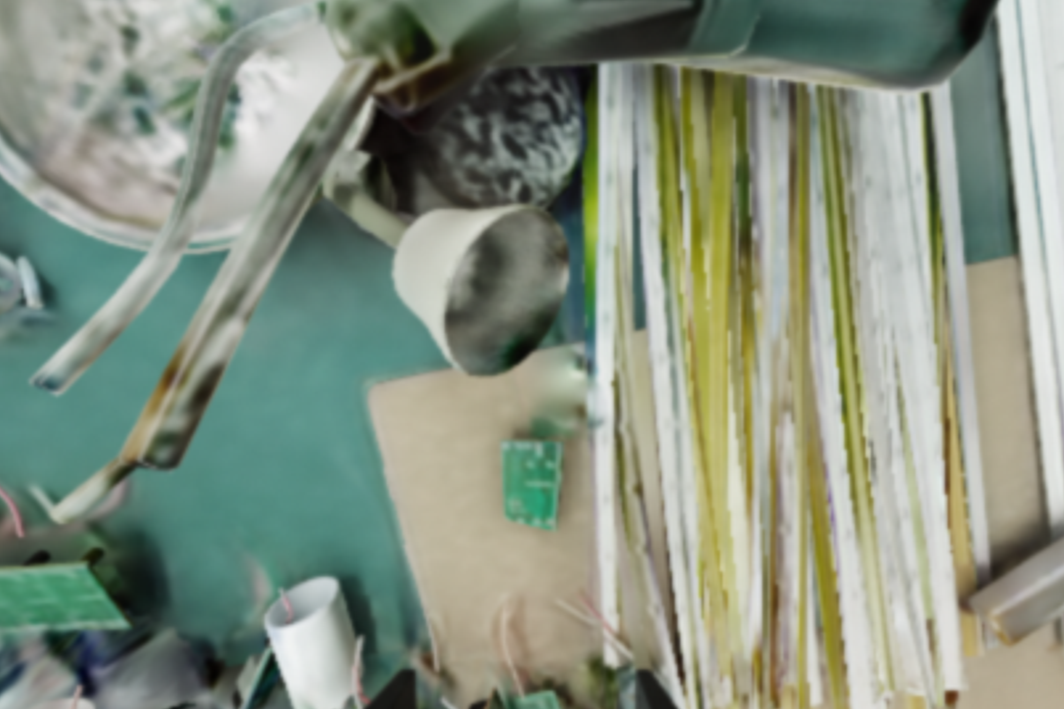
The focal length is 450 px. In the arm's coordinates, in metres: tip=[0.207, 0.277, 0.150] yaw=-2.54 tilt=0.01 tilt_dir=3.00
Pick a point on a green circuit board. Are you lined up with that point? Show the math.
Green circuit board: pixel (543, 496)
Going straight down, the gripper lands at: (534, 493)
Gap right in the picture ≈ 0.004 m
Gap up in the picture ≈ -0.001 m
Picture right, in the arm's axes = (cos(yaw), sin(yaw)) = (cos(-2.54), sin(-2.54)) = (-0.824, -0.566)
Picture up, in the arm's axes = (-sin(yaw), cos(yaw)) = (0.566, -0.824)
Move = gap right * picture right + gap up * picture up = 0.004 * (-0.824, -0.566) + (-0.001) * (0.566, -0.824) = (-0.004, -0.001) m
New position = tip + move = (0.207, 0.277) + (-0.004, -0.001) = (0.203, 0.276) m
Length of the move = sqrt((-0.004)^2 + (-0.001)^2) = 0.004 m
Lined up (within 0.02 m)? 0.004 < 0.02, so yes
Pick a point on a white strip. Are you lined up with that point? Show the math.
White strip: pixel (1017, 85)
Going straight down, the gripper lands at: (534, 493)
Gap right in the picture ≈ 0.175 m
Gap up in the picture ≈ 0.150 m
Picture right, in the arm's axes = (cos(yaw), sin(yaw)) = (cos(-2.54), sin(-2.54)) = (-0.824, -0.566)
Picture up, in the arm's axes = (-sin(yaw), cos(yaw)) = (0.566, -0.824)
Move = gap right * picture right + gap up * picture up = 0.175 * (-0.824, -0.566) + 0.150 * (0.566, -0.824) = (-0.059, -0.223) m
New position = tip + move = (0.207, 0.277) + (-0.059, -0.223) = (0.148, 0.054) m
Length of the move = sqrt((-0.059)^2 + (-0.223)^2) = 0.231 m
Lined up (within 0.02 m)? 0.231 >= 0.02, so no
